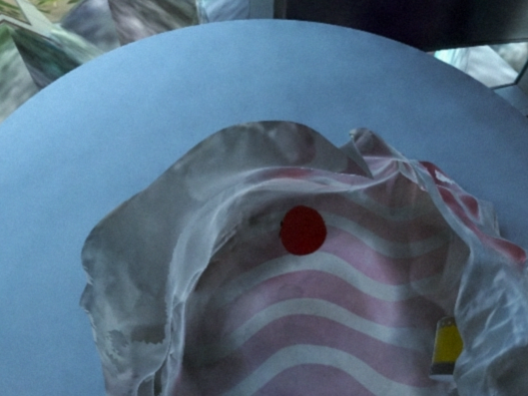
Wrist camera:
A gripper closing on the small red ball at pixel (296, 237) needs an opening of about 0.042 m.
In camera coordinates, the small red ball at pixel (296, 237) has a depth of 0.308 m.
